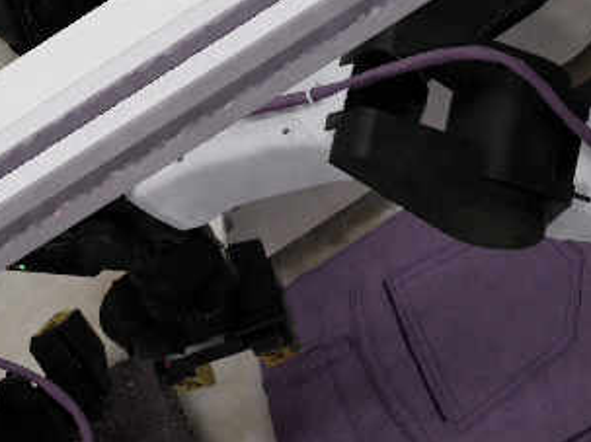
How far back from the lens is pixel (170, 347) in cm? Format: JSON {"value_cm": 216}
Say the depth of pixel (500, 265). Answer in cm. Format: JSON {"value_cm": 226}
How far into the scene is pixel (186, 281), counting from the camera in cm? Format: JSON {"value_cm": 210}
